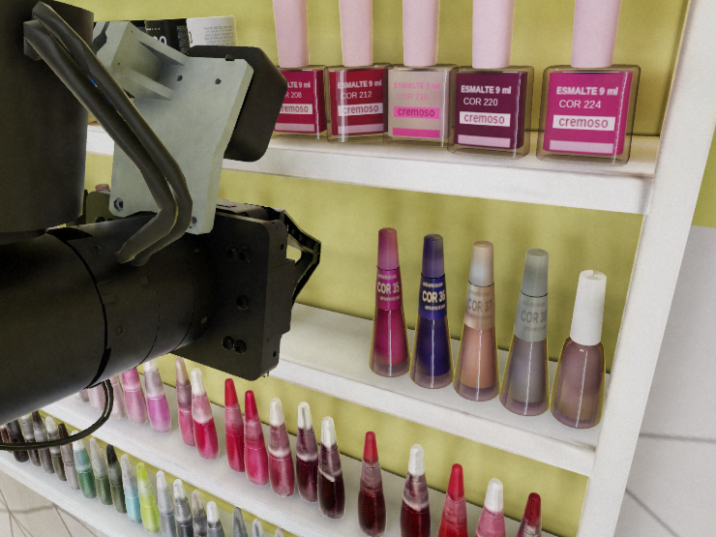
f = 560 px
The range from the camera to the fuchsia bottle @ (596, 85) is 23.0 cm.
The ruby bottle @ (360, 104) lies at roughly 29.4 cm from the camera.
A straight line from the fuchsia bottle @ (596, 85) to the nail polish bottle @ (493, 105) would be 4.2 cm long.
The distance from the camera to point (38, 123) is 13.5 cm.
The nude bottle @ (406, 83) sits 27.4 cm from the camera.
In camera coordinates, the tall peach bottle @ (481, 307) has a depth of 30.8 cm.
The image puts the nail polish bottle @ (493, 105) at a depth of 25.2 cm.
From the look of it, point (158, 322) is 19.7 cm from the camera.
